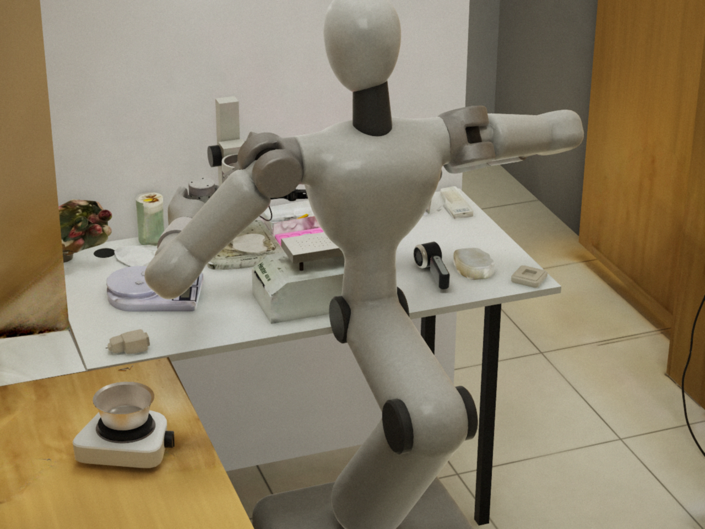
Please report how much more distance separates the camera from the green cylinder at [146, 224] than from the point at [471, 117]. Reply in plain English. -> 0.57 metres.
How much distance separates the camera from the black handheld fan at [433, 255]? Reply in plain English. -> Estimated at 3.72 metres.
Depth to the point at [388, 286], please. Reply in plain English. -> The depth is 3.32 metres.
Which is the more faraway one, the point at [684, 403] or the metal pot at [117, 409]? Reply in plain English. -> Probably the point at [684, 403].
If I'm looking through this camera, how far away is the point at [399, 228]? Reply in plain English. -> Roughly 3.25 metres from the viewpoint.
